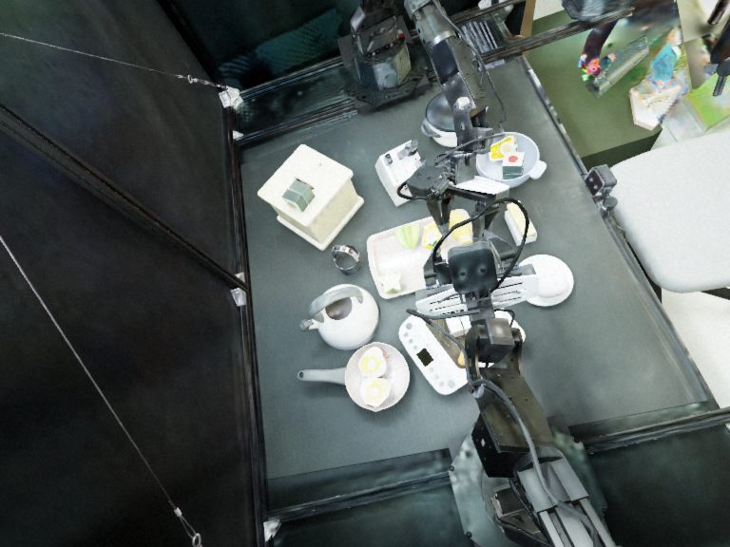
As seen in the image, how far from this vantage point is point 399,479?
26.50 inches

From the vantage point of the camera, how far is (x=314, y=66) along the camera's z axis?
1106mm

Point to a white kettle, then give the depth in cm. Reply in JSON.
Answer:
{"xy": [344, 303], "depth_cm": 81.8}

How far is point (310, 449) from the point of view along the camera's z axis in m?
0.723

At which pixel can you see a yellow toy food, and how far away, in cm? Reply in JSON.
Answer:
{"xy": [499, 148], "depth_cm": 83.8}

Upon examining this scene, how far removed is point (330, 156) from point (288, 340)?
0.459 m

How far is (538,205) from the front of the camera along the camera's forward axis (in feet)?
2.653

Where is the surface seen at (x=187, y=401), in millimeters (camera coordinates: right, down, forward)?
(-265, 191, 605)

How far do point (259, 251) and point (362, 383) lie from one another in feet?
1.304

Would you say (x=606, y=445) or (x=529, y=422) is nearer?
(x=529, y=422)

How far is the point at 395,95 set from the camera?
96.2cm

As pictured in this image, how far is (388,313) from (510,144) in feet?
1.398

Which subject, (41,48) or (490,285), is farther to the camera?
(41,48)

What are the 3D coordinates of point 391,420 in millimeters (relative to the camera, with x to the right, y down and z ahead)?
(46, 258, 712)

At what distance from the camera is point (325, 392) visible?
758 millimetres

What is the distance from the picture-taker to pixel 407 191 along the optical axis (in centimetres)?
84.7

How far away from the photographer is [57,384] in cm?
41.2

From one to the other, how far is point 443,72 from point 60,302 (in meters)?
0.584

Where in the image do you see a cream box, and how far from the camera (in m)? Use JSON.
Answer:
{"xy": [336, 186], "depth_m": 0.803}

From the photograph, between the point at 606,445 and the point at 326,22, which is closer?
the point at 606,445
